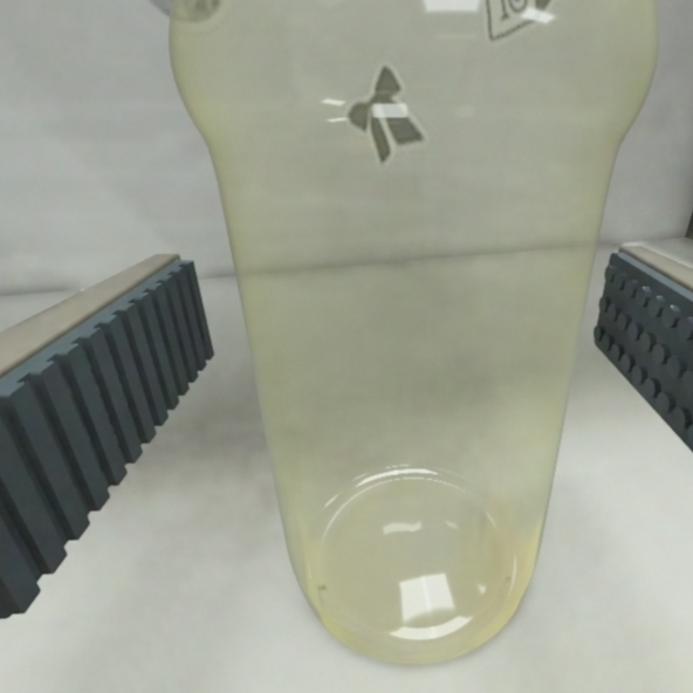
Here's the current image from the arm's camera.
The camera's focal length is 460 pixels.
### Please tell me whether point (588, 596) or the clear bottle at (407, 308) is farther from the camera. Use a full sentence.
Ranking point (588, 596) and the clear bottle at (407, 308) by depth, the farther comes out as point (588, 596).

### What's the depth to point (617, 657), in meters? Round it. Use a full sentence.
Point (617, 657) lies at roughly 0.09 m from the camera.

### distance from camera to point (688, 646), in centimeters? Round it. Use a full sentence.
Point (688, 646) has a depth from the camera of 8 cm.

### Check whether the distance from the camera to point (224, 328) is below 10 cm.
Nope

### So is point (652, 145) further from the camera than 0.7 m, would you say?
Nope

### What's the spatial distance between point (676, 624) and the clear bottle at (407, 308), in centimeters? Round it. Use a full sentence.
A string stretched from point (676, 624) to the clear bottle at (407, 308) would measure 10 cm.

